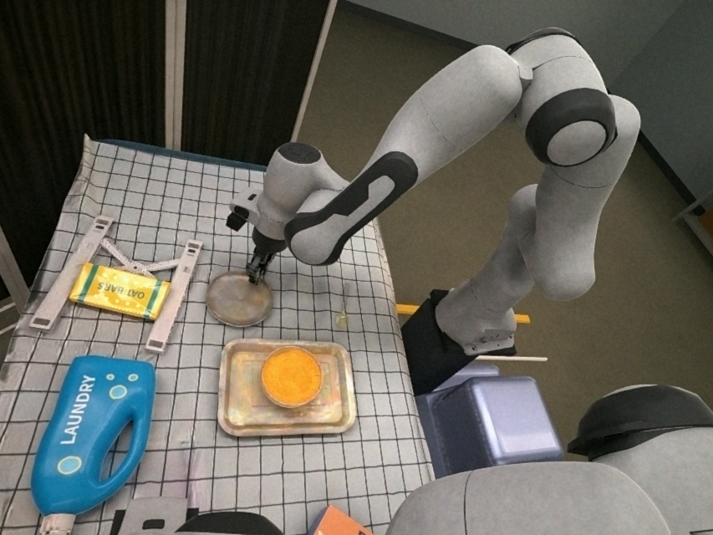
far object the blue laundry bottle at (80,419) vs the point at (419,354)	The point at (419,354).
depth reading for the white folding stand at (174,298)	0.852 meters.
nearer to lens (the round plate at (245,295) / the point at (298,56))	The round plate at (245,295).
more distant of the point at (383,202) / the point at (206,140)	The point at (206,140).
